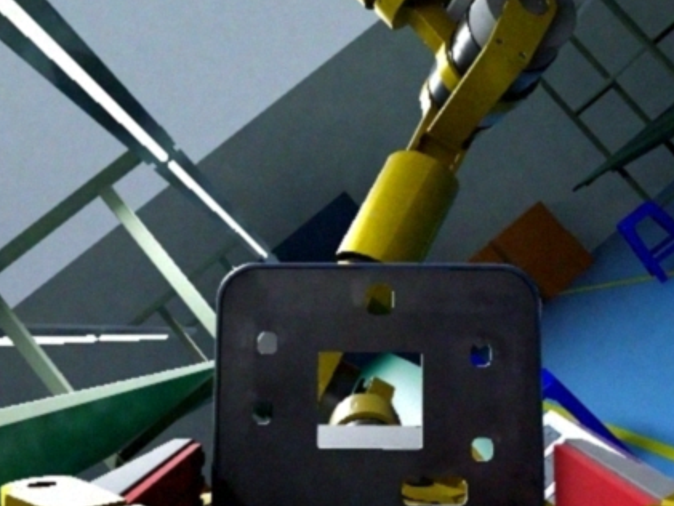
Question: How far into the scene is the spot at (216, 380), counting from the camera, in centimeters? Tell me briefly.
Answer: Estimated at 15.9 cm.

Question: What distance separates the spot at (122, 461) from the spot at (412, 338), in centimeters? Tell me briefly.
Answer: approx 195.2 cm

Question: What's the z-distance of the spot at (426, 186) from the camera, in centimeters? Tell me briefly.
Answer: Somewhere near 54.5 cm.

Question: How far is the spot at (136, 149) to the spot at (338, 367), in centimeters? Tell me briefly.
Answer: Just about 152.1 cm.

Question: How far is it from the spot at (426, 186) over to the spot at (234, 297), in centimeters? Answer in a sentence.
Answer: I'd say 40.0 cm.

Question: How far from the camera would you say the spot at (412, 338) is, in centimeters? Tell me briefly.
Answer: Looks like 15.9 cm.

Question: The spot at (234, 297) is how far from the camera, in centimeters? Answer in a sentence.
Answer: I'd estimate 16.2 cm.

